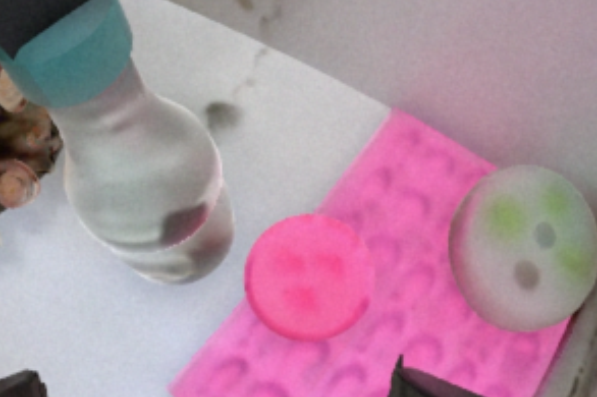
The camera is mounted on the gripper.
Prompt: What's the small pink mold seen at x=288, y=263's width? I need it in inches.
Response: approx. 2.1 in

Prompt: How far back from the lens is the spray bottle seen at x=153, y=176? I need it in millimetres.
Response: approx. 126 mm

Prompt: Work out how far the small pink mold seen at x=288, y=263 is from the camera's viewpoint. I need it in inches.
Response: approx. 7.3 in

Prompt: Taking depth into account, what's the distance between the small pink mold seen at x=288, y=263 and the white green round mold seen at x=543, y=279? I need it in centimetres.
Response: approx. 10.8 cm

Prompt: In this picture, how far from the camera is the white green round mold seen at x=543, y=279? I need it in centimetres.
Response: approx. 15.4 cm

